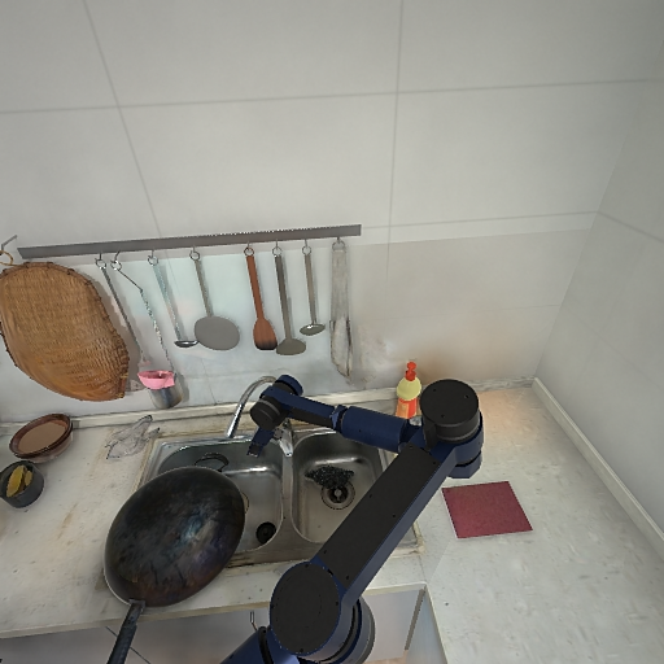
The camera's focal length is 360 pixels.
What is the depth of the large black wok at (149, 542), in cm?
94.1
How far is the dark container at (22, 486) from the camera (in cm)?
111.0
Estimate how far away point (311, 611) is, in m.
0.390
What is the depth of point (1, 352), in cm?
109.3
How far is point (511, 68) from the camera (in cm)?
79.2
